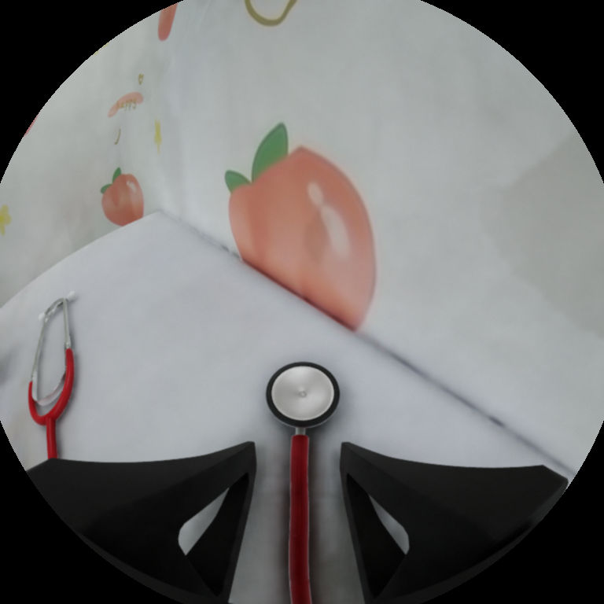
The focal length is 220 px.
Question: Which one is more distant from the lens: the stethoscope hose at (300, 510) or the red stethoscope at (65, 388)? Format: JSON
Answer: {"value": "red stethoscope"}

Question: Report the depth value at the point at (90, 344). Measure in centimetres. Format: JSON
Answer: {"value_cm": 13}

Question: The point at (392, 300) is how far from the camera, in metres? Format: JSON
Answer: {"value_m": 0.12}

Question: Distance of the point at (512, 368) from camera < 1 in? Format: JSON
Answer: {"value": false}

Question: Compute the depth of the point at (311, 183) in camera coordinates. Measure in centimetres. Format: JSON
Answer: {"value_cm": 12}

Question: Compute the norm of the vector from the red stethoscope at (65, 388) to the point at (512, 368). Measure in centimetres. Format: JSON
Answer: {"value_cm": 28}

